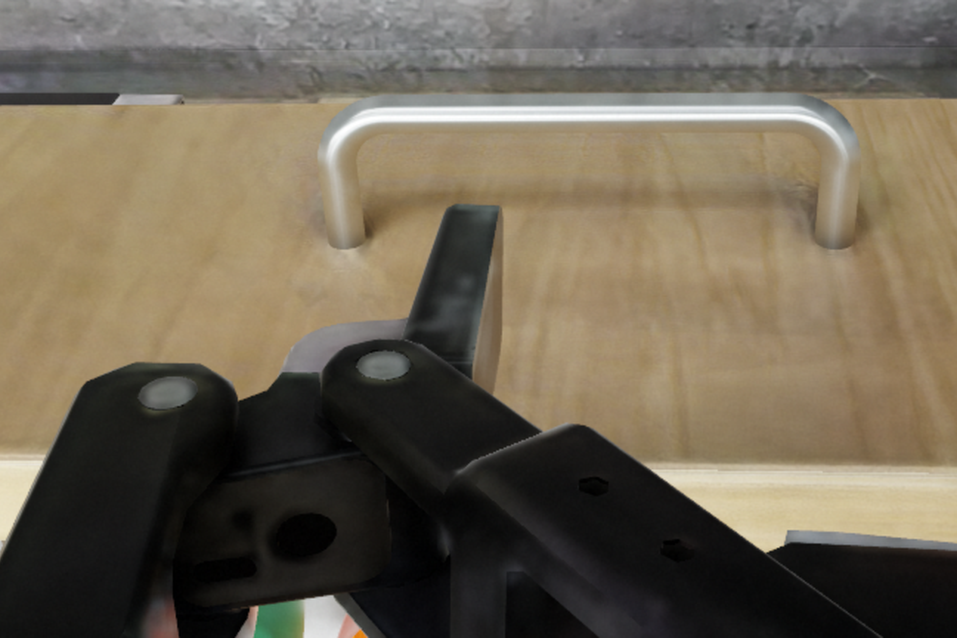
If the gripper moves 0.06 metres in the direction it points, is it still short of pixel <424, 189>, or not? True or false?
true
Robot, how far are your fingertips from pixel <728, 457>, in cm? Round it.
5 centimetres
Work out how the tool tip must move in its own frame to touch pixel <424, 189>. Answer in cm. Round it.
7 centimetres left / 4 centimetres down / 11 centimetres forward
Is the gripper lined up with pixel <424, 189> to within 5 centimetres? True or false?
false
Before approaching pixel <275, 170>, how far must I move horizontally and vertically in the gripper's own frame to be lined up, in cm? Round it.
11 centimetres left / 4 centimetres down
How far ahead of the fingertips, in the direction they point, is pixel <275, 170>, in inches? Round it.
5 inches
